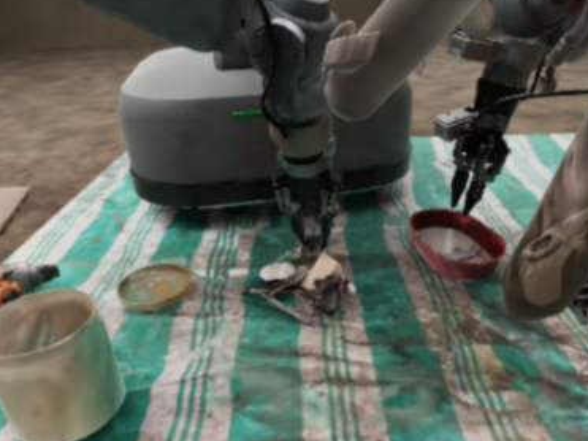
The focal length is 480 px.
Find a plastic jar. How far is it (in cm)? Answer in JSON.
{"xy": [34, 387], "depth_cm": 46.1}
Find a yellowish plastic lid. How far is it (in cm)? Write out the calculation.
Position in the image: (149, 291)
Edge pixels: (118, 296), (191, 278)
Size in the image = sqrt((191 - 118)**2 + (296 - 278)**2) = 75 px
Real size ~ 11.1 cm
Depth = focal length * real size / size in the image = 480 * 11.1 / 75 = 71.0 cm
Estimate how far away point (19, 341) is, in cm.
53.5
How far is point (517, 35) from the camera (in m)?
0.635
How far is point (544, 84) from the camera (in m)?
0.405
